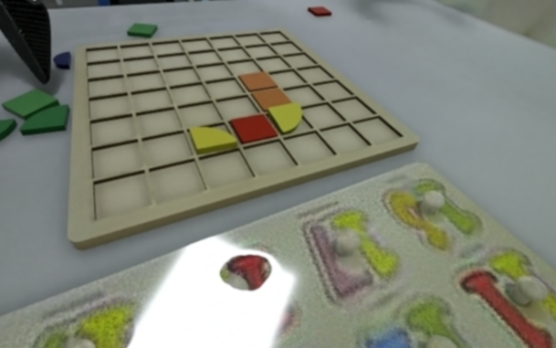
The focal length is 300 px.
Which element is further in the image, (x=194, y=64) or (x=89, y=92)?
(x=194, y=64)

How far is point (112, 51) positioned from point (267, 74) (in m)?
0.15

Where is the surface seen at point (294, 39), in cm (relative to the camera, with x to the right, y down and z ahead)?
(1.8, -15.5, 32.9)

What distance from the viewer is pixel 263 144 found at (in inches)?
8.01

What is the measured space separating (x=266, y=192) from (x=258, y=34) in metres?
0.23

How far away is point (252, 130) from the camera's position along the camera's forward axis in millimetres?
206

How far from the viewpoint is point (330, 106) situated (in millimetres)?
245

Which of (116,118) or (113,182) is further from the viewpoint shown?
(116,118)

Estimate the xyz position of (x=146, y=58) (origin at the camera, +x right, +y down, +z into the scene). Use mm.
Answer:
(-126, -112, 266)

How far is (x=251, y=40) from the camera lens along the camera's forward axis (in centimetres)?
32.2

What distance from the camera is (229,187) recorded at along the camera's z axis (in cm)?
17.0

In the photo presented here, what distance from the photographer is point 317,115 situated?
0.24 meters

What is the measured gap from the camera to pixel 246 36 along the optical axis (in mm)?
328

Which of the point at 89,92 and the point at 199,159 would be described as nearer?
the point at 199,159

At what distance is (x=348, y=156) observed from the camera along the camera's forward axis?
20.2 centimetres

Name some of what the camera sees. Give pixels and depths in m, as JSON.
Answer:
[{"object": "wooden grid board", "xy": [173, 78], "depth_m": 0.249}]

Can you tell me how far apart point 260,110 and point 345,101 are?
0.08 metres

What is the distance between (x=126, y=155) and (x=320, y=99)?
0.528ft
